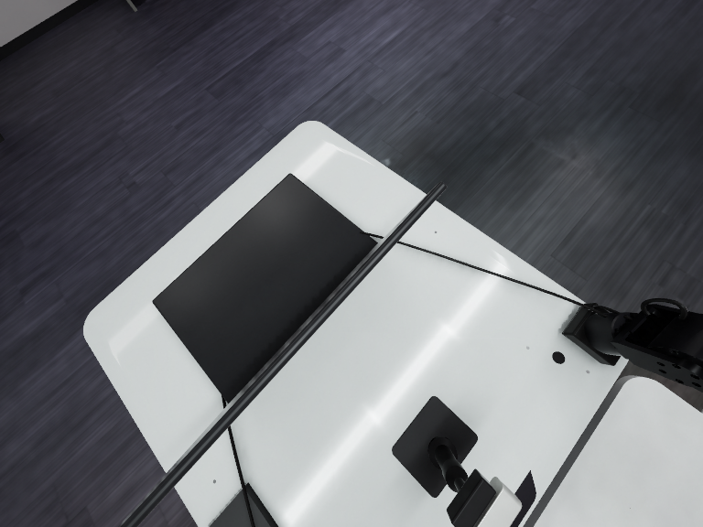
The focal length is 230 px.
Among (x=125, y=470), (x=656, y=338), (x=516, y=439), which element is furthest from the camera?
(x=125, y=470)

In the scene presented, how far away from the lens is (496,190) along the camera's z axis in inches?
50.15

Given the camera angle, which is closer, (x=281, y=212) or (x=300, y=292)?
(x=300, y=292)

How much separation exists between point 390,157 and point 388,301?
1.231 metres

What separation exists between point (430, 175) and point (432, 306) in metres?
1.155

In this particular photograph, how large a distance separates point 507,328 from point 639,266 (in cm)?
133.7

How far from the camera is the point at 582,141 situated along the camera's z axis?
1.314m

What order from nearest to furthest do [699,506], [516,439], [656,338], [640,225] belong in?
[656,338] → [516,439] → [699,506] → [640,225]

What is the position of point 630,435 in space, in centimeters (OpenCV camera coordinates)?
(49.3, 30.5, 40.0)

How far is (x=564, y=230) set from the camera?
3.864 ft

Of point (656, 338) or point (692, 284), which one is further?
point (692, 284)

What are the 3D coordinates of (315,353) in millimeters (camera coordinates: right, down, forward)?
(-64, 161, 403)

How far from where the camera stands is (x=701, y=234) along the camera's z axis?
43.80 inches

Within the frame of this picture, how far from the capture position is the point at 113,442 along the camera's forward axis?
1.079 m

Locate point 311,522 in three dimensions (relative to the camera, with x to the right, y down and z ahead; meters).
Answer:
(-0.059, 0.387, 0.337)

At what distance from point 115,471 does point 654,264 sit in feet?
8.943

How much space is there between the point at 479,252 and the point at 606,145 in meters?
1.634

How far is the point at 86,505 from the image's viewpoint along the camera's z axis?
1015 mm

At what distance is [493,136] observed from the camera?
4.513ft

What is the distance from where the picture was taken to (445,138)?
140.3cm

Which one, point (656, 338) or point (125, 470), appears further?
point (125, 470)

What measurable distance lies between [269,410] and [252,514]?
13.3 cm

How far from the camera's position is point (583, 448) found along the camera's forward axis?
40.1 centimetres
